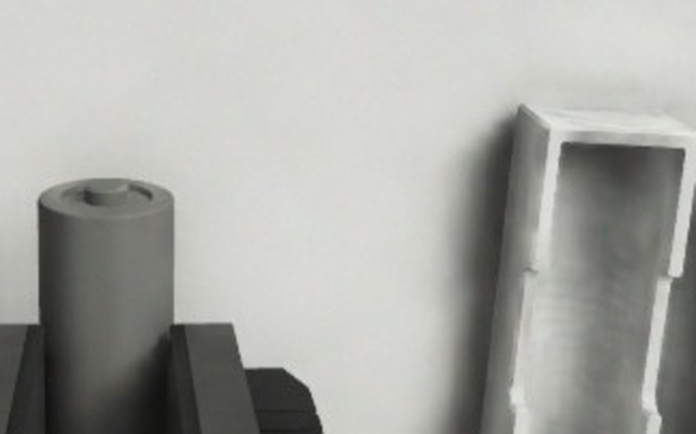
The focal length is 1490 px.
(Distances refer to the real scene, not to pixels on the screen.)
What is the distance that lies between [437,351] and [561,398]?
0.060 ft

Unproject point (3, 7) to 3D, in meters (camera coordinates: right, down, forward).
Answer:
(-0.042, -0.026, 0.180)

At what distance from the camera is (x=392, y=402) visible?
203 millimetres

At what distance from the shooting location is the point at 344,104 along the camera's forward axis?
19.0 centimetres

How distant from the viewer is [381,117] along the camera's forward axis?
192 mm

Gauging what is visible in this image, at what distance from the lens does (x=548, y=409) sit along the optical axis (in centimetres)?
20.6

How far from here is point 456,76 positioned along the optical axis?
0.629 ft

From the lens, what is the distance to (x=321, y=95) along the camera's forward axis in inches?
7.46

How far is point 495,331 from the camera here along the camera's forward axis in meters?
0.201

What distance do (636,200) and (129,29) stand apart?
0.068 metres

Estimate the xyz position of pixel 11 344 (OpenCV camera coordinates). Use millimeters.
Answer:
(-33, 13, 146)

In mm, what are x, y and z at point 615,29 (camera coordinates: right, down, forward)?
(34, -24, 193)

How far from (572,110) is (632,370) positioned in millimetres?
35

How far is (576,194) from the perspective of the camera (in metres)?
0.198

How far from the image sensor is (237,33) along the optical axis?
18.6 centimetres
